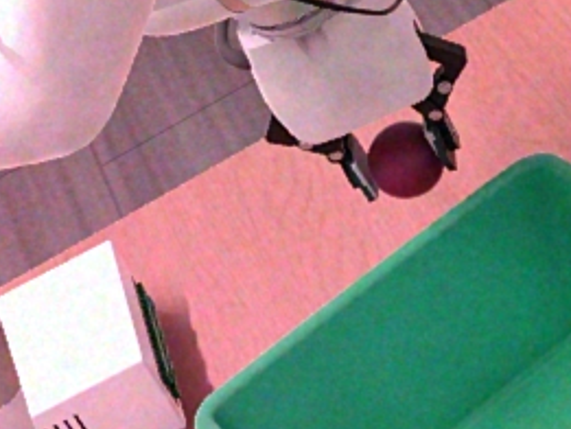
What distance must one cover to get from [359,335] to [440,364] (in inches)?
2.55

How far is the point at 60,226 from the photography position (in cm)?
343.5

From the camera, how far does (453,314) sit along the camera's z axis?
5.126 feet

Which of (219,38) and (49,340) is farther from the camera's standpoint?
(49,340)

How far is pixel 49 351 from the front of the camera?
5.688ft

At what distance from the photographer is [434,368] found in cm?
156.7

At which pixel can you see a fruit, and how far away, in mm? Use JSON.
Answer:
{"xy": [405, 156], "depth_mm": 1616}

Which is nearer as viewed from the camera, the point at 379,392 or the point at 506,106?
the point at 379,392

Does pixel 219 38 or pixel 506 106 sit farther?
pixel 506 106

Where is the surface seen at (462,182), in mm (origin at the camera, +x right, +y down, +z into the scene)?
(134, -24, 1803)

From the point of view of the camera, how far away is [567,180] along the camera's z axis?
152.5cm

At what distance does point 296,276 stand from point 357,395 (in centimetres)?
26.8

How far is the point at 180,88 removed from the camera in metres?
3.579

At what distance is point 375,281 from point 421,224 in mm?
259

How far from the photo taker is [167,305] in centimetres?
184.9

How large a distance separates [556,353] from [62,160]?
6.705ft

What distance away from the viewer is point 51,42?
105.8cm

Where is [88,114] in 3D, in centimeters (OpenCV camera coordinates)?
(-8.8, -4.5, 107.8)
